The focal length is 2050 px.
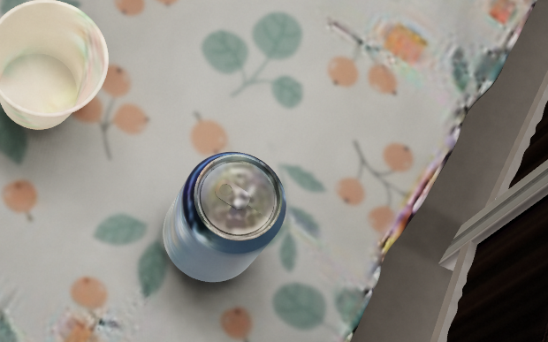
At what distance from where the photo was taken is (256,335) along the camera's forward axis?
1363 mm

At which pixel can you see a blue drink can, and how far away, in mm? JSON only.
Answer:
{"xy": [202, 230], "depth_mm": 1263}

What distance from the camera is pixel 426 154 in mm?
1414

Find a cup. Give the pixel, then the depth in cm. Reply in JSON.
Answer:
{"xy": [35, 43], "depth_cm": 136.1}

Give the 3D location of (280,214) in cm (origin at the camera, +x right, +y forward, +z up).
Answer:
(0.4, 127.4, -2.7)

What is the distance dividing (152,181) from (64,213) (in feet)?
0.208

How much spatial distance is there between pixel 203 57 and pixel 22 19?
0.143m

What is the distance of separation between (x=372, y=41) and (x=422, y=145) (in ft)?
0.263

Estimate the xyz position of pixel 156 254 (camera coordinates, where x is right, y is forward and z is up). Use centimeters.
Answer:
(-7.8, 136.3, -5.5)

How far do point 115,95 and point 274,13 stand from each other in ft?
0.417

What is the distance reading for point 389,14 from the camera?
1.433 meters

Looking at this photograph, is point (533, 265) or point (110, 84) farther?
point (533, 265)

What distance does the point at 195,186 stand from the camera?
4.133 ft

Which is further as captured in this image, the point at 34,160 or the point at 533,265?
the point at 533,265

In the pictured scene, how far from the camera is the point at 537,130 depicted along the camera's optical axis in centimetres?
206.5

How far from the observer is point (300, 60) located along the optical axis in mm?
1414

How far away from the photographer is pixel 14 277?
134.3 centimetres

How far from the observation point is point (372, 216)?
4.583ft
